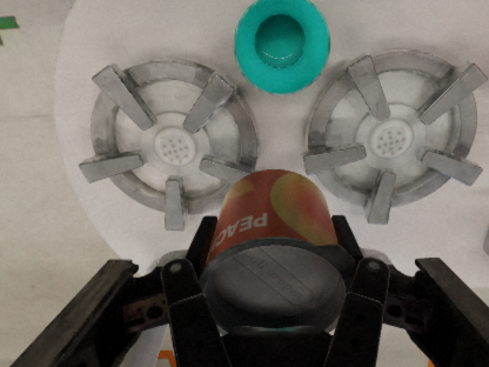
how much further does the gripper need to advance to be level with the teal cup
[m] A rough figure will do.
Looks like 0.08 m.
I need to center on the teal cup. Shift left or right?
The teal cup? right.
